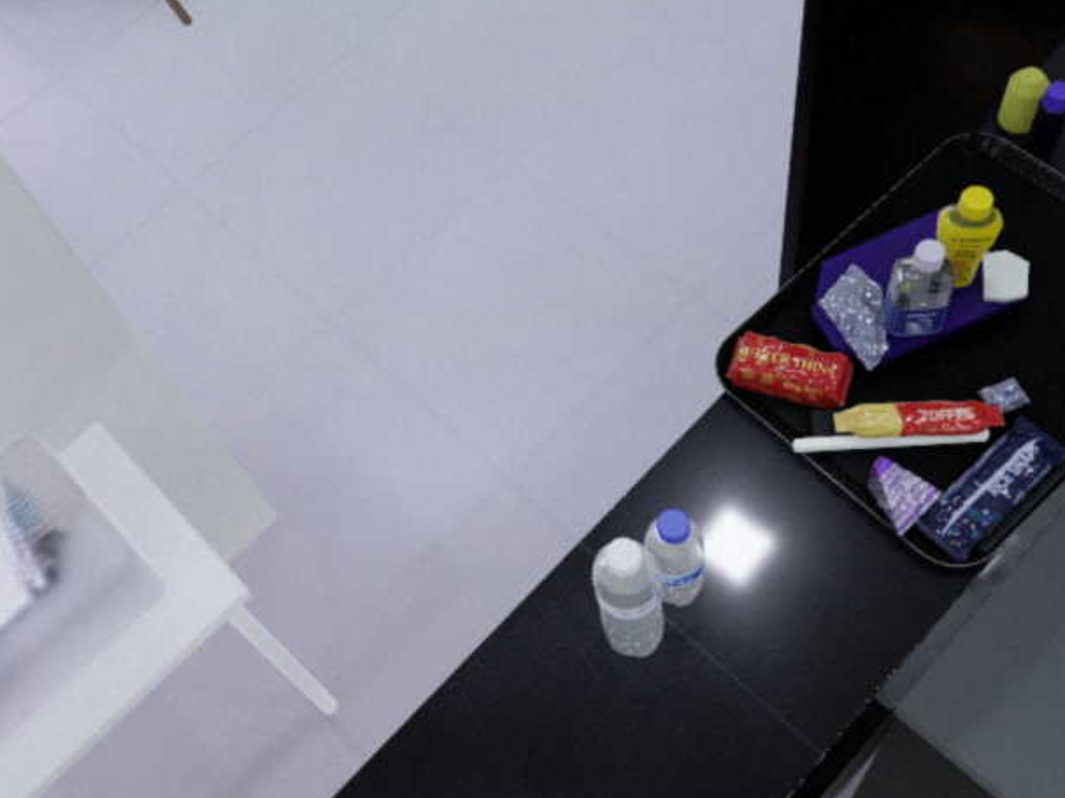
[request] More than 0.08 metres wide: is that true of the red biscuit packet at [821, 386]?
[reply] No
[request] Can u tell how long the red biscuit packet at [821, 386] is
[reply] Around 0.13 metres, longest side.
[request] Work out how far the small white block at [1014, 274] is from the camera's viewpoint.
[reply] Close to 1.40 metres.
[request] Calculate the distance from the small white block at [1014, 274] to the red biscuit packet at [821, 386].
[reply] Just about 0.25 metres.
